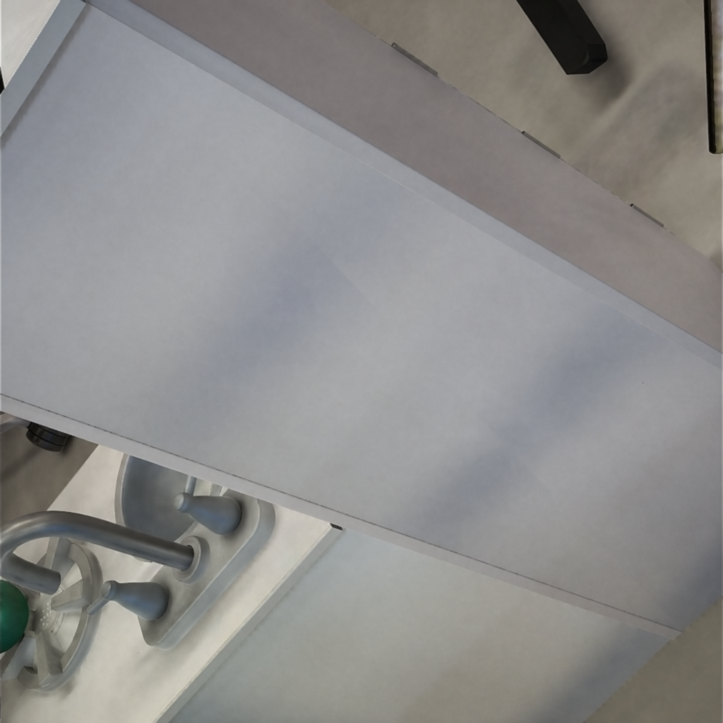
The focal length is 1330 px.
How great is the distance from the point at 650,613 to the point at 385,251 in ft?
1.74

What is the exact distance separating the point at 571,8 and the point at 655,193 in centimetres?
26.3

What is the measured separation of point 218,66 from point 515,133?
0.49 m

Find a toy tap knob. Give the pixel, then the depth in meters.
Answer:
(205, 510), 0.991 meters

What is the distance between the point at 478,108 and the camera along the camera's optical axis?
1.11m

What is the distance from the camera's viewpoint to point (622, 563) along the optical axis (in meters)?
1.11

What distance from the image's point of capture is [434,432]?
0.93 metres

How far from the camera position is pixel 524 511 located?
1021 millimetres

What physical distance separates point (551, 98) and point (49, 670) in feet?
2.93

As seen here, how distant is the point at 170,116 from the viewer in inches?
27.48

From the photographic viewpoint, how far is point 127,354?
0.79 m

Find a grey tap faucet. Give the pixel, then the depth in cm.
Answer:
(58,521), 95.6 cm

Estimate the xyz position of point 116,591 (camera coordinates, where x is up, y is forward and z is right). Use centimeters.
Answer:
(-17.6, 101.6, -18.8)

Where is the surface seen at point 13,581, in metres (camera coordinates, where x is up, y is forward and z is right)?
(-0.166, 1.003, -0.263)

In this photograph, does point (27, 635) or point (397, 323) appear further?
point (27, 635)

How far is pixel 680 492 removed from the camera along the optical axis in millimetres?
1071

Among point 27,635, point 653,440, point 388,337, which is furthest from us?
point 27,635

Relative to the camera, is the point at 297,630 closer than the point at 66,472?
Yes

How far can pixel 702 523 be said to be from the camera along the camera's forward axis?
1110 millimetres
